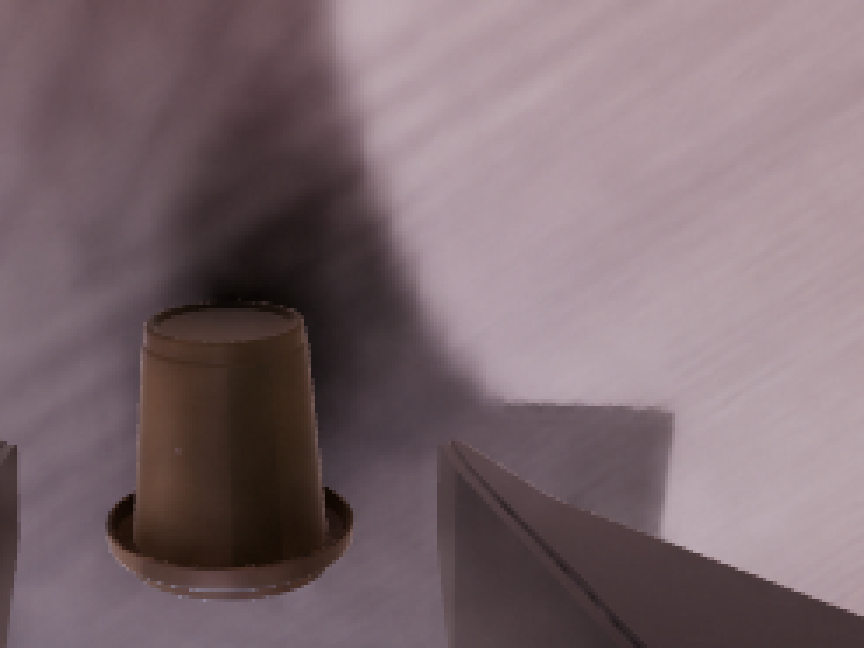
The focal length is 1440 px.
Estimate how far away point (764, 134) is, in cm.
17.2
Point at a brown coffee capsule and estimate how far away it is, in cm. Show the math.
Position in the image: (260, 495)
Edge pixels: (229, 302), (229, 602)
Apparent size = 602 − 302 = 300 px
Real size ≈ 3.8 cm
Distance = focal length × real size / apparent size = 1440 × 3.8 / 300 = 18.2 cm
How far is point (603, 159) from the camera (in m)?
0.174
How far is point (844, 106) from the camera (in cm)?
17.0
